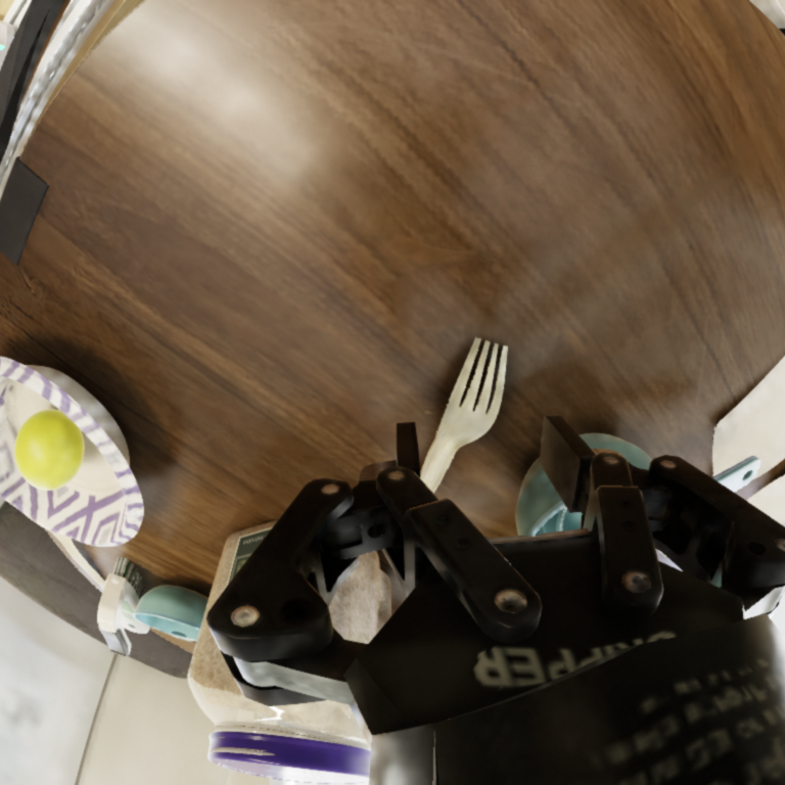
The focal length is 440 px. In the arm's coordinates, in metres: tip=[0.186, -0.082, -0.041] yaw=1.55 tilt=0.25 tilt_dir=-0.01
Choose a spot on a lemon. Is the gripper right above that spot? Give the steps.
Lemon: pixel (51, 448)
Going straight down, the gripper lands at: (463, 387)
Gap right in the picture ~ -0.223 m
Gap up in the picture ~ -0.011 m
Picture right, in the arm's axes = (cos(yaw), sin(yaw)) = (cos(1.55), sin(1.55)) = (0.021, 1.000)
Picture up, in the arm's axes = (-sin(yaw), cos(yaw)) = (-1.000, 0.021)
Move = gap right * picture right + gap up * picture up = -0.223 * (0.021, 1.000) + (-0.011) * (-1.000, 0.021) = (0.006, -0.223) m
New position = tip + move = (0.186, -0.082) + (0.006, -0.223) = (0.192, -0.305) m
Distance to move = sqrt(0.006**2 + (-0.223)**2) = 0.223 m
Lined up (within 0.02 m)? 0.223 >= 0.02, so no
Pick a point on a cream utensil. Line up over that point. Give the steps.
Cream utensil: pixel (472, 424)
Going straight down, the gripper lands at: (463, 387)
Gap right in the picture ~ 0.004 m
Gap up in the picture ~ -0.020 m
Picture right, in the arm's axes = (cos(yaw), sin(yaw)) = (cos(1.55), sin(1.55)) = (0.021, 1.000)
Picture up, in the arm's axes = (-sin(yaw), cos(yaw)) = (-1.000, 0.021)
Move = gap right * picture right + gap up * picture up = 0.004 * (0.021, 1.000) + (-0.020) * (-1.000, 0.021) = (0.020, 0.004) m
New position = tip + move = (0.186, -0.082) + (0.020, 0.004) = (0.206, -0.078) m
Distance to move = sqrt(0.020**2 + 0.004**2) = 0.02040 m
Lined up to begin with (within 0.02 m)? 0.02040 >= 0.02, so no
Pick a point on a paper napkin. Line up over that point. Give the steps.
Paper napkin: pixel (781, 415)
Going straight down, the gripper lands at: (463, 387)
Gap right in the picture ~ 0.256 m
Gap up in the picture ~ -0.045 m
Picture right, in the arm's axes = (cos(yaw), sin(yaw)) = (cos(1.55), sin(1.55)) = (0.021, 1.000)
Picture up, in the arm's axes = (-sin(yaw), cos(yaw)) = (-1.000, 0.021)
Move = gap right * picture right + gap up * picture up = 0.256 * (0.021, 1.000) + (-0.045) * (-1.000, 0.021) = (0.050, 0.255) m
New position = tip + move = (0.186, -0.082) + (0.050, 0.255) = (0.236, 0.173) m
Distance to move = sqrt(0.050**2 + 0.255**2) = 0.260 m
Lined up to begin with (within 0.02 m)? 0.260 >= 0.02, so no
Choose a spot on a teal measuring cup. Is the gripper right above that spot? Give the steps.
Teal measuring cup: pixel (158, 612)
Going straight down, the gripper lands at: (463, 387)
Gap right in the picture ~ -0.221 m
Gap up in the picture ~ -0.175 m
Picture right, in the arm's axes = (cos(yaw), sin(yaw)) = (cos(1.55), sin(1.55)) = (0.021, 1.000)
Picture up, in the arm's axes = (-sin(yaw), cos(yaw)) = (-1.000, 0.021)
Move = gap right * picture right + gap up * picture up = -0.221 * (0.021, 1.000) + (-0.175) * (-1.000, 0.021) = (0.170, -0.225) m
New position = tip + move = (0.186, -0.082) + (0.170, -0.225) = (0.356, -0.307) m
Distance to move = sqrt(0.170**2 + (-0.225)**2) = 0.282 m
Lined up (within 0.02 m)? 0.282 >= 0.02, so no
